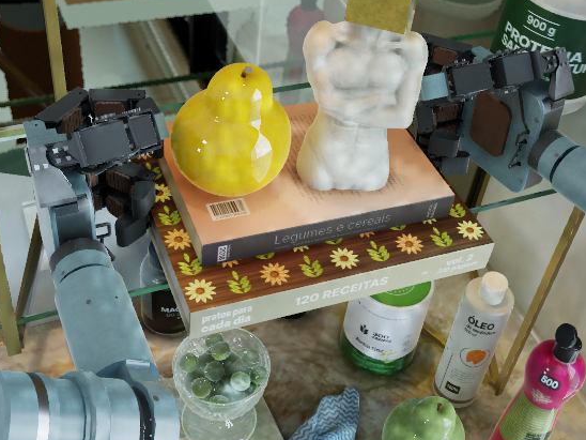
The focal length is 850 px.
- distance camera to the yellow pear at (246,131): 653 millimetres.
- the green pear at (421,439) depth from viewpoint: 998 millimetres.
- d(the glass bowl at (219,437), the spot at (187,125)): 498 millimetres.
- foreground pick, the cookbook at (341,264) vs the spot at (247,27): The cookbook at (341,264).
- the glass bowl at (219,437) range from camera: 1033 millimetres.
- camera range to the white statuette at (374,54): 639 millimetres.
- far object the pink bottle at (559,379) vs the spot at (395,323): The spot at (395,323).
- distance from camera to the spot at (279,6): 883 millimetres.
